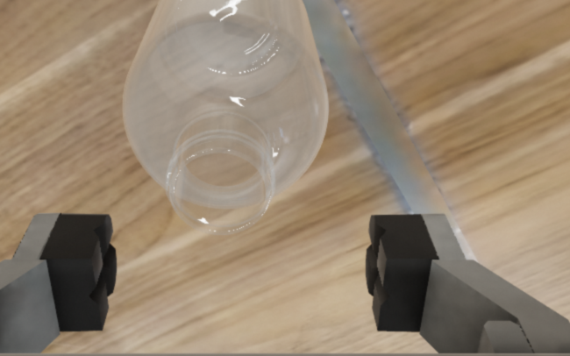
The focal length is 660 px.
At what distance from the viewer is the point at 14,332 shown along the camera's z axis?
11.5 cm

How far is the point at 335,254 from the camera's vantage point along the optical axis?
343mm

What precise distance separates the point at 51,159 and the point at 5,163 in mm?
22

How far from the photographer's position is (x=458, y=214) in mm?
334

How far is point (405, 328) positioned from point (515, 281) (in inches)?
9.80

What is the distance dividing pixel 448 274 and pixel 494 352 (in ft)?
0.065

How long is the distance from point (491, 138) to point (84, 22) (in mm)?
191

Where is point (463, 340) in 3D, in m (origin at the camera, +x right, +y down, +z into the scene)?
(0.031, 0.029, 0.119)

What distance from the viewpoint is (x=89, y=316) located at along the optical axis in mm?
125

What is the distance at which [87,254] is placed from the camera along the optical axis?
0.119 meters

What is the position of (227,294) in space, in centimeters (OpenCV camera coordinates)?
(-3.1, 6.2, 35.3)

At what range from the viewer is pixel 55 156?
12.06 inches

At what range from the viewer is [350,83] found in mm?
295

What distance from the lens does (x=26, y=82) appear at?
11.31 inches
